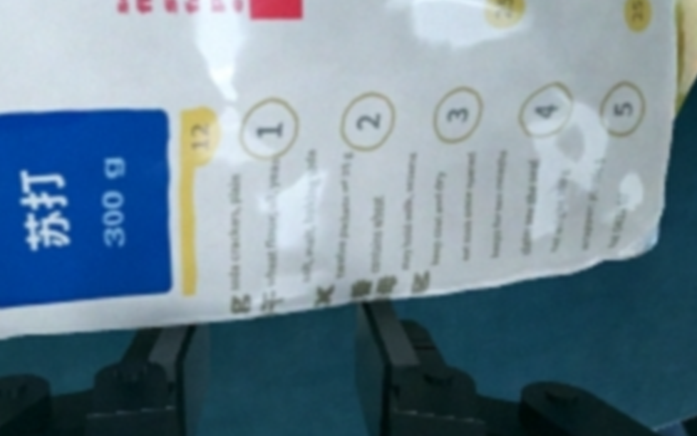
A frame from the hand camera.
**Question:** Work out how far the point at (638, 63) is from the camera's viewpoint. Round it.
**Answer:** From the lens, the point at (638, 63) is about 6 inches away.

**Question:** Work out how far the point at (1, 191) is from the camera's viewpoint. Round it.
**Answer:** From the lens, the point at (1, 191) is about 4 inches away.

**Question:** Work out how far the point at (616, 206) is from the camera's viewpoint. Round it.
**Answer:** From the lens, the point at (616, 206) is about 7 inches away.

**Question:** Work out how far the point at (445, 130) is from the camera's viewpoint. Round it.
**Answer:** From the lens, the point at (445, 130) is about 6 inches away.

